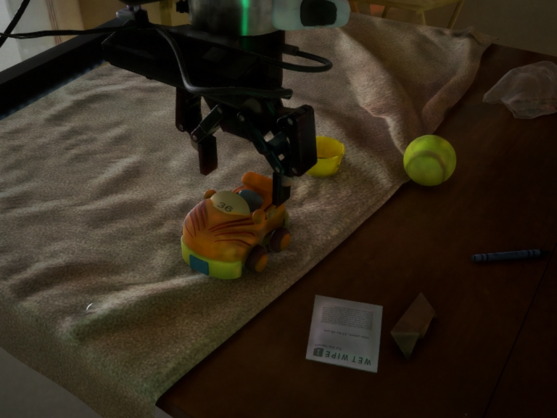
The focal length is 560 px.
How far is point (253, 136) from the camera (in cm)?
50.6
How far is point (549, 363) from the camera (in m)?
0.490
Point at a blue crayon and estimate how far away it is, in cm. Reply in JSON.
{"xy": [491, 255], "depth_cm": 59.6}
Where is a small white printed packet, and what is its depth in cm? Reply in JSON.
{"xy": [341, 330], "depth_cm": 51.1}
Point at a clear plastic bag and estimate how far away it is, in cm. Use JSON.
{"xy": [537, 98], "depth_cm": 87.3}
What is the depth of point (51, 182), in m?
0.696
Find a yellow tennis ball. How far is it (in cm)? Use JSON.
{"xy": [423, 162], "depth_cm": 67.5}
